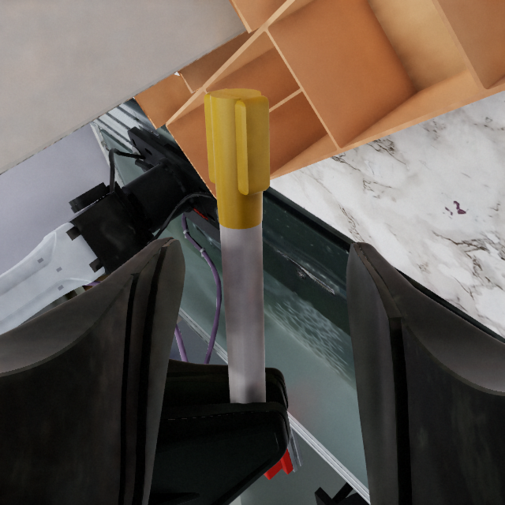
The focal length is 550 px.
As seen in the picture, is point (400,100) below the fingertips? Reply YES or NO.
NO
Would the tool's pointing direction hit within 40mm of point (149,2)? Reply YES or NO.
NO
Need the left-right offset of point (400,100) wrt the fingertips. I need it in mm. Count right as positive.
58
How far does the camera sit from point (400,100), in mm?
249
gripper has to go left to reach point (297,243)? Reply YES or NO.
NO
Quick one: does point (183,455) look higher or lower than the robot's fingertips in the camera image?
lower
